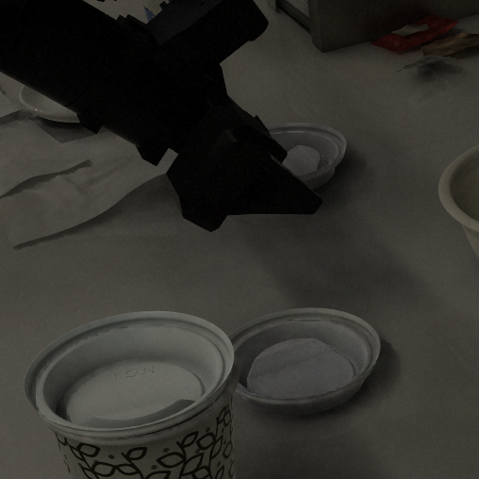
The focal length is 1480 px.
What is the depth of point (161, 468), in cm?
61.7
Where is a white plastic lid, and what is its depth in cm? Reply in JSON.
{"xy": [278, 365], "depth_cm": 83.4}
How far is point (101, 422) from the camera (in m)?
0.62
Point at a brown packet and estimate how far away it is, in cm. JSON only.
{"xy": [449, 47], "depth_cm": 119.8}
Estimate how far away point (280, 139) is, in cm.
107.7
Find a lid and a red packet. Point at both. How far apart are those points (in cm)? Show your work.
Lid: pixel (116, 399), depth ≈ 64.5 cm
Red packet: pixel (432, 27), depth ≈ 122.8 cm
Offset across the image ≈ 35.1 cm
Depth offset = 122.8 − 64.5 = 58.3 cm
Total distance = √(offset across the image² + depth offset²) = √(35.1² + 58.3²) = 68.1 cm
